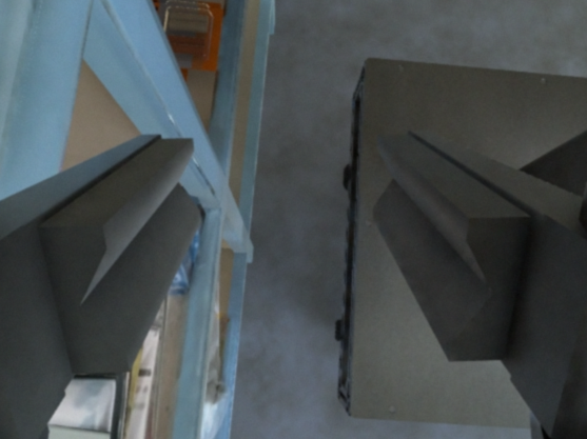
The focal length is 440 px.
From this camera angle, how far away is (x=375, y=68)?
73.2cm

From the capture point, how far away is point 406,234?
87 millimetres

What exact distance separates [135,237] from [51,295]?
0.022 meters

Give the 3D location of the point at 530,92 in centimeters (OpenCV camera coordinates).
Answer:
(39.7, -21.4, 73.3)

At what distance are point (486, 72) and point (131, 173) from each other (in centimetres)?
78.9

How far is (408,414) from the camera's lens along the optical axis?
0.625 meters

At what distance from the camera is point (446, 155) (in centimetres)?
8.0

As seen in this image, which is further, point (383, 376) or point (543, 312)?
point (383, 376)

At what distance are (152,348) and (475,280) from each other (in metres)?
0.440

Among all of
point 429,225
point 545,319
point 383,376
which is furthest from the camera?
point 383,376

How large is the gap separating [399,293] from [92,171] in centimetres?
62.9

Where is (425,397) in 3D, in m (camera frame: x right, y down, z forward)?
(0.190, 0.257, 0.631)

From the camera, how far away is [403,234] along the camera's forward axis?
0.088 meters

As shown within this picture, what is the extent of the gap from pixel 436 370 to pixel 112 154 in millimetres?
649

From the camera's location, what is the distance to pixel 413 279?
0.249 feet

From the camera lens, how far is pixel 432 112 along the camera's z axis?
2.362 feet

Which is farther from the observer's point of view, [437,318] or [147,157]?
[147,157]

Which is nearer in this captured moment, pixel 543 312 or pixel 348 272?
pixel 543 312

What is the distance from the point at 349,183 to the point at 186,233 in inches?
28.96

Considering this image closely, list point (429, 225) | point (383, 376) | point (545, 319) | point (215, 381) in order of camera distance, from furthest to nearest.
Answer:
point (215, 381) > point (383, 376) > point (429, 225) > point (545, 319)

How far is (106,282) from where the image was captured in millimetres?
62

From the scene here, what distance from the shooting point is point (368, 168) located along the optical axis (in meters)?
0.697

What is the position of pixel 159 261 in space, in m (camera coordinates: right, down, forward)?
(-0.024, 0.007, 0.079)
